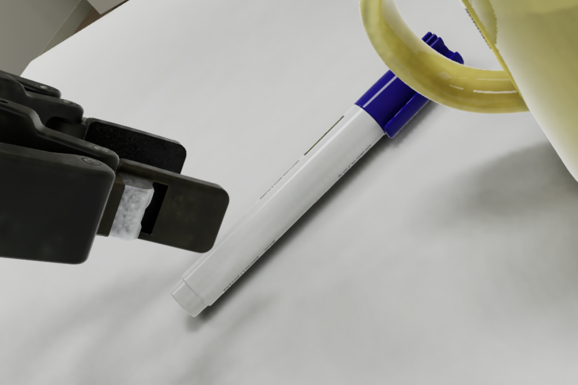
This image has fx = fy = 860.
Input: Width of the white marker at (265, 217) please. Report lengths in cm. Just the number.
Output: 1.5
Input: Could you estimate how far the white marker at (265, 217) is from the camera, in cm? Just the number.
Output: 29.7
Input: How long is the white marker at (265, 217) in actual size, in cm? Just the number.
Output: 9.3
